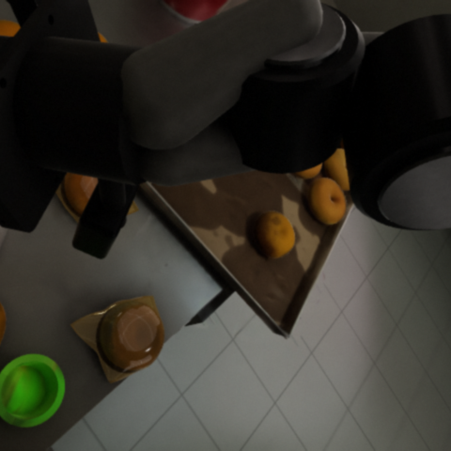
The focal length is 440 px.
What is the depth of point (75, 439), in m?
1.220
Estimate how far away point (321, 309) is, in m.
1.919
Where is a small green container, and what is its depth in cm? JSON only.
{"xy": [23, 389], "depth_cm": 48.4}
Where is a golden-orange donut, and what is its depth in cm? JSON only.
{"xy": [322, 205], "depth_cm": 82.0}
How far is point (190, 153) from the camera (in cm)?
18.2
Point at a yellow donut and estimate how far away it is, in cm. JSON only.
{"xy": [273, 234], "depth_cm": 72.2}
